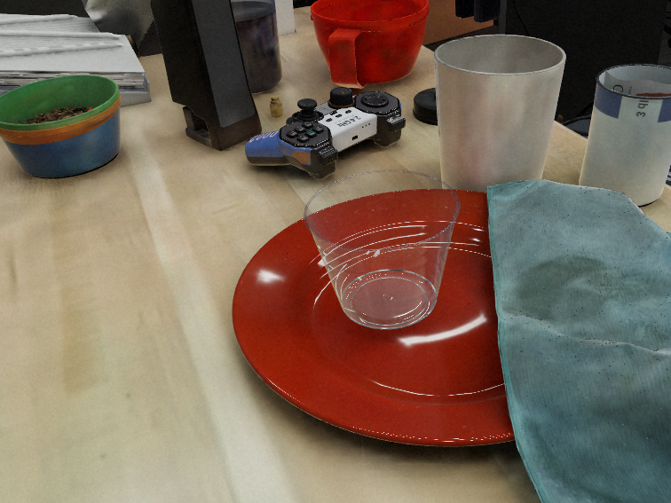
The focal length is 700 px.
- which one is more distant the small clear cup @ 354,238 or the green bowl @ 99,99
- the green bowl
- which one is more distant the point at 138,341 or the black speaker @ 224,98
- the black speaker @ 224,98
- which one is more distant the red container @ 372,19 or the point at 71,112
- the red container @ 372,19
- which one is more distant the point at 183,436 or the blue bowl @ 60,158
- the blue bowl @ 60,158
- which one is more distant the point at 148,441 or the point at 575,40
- the point at 575,40
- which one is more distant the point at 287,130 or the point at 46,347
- the point at 287,130
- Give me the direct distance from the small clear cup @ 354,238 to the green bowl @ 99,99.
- 0.389 m
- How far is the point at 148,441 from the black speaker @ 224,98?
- 0.384 m
